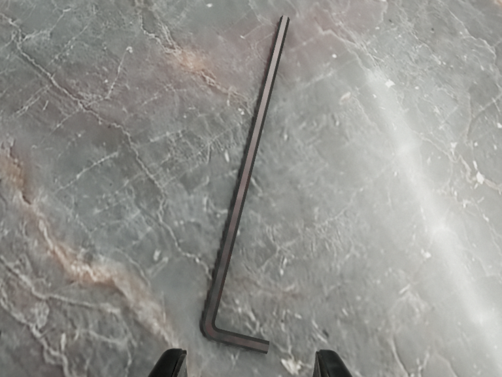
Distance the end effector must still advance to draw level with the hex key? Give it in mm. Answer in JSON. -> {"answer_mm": 78}
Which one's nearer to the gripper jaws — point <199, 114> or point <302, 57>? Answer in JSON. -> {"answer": "point <199, 114>"}
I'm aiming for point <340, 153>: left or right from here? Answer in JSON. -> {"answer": "right"}
